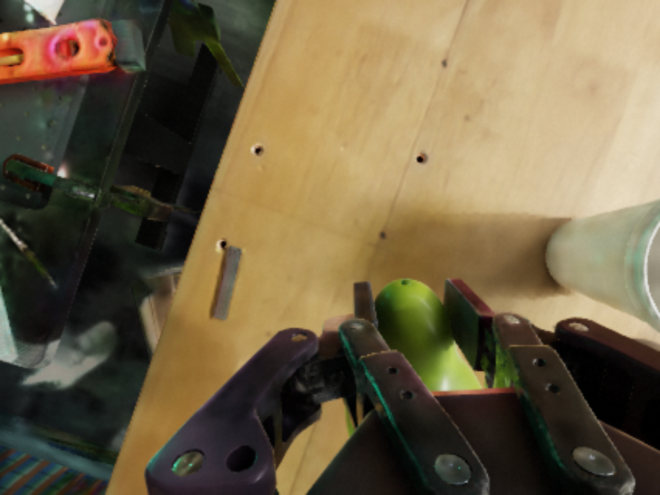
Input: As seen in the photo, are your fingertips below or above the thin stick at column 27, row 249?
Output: below
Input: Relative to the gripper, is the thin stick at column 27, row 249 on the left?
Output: yes
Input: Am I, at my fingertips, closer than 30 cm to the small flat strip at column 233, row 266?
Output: yes
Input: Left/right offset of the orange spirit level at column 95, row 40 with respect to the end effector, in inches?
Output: 10.0 in left
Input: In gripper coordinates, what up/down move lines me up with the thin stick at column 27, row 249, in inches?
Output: 1.8 in down
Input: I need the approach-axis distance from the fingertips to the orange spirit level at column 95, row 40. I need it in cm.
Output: 25.7 cm
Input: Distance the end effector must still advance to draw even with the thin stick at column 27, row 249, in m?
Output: 0.229 m
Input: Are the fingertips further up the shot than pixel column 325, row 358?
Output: yes
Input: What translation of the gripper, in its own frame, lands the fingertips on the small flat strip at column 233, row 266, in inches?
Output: 4.4 in left; 1.3 in down; 5.4 in forward
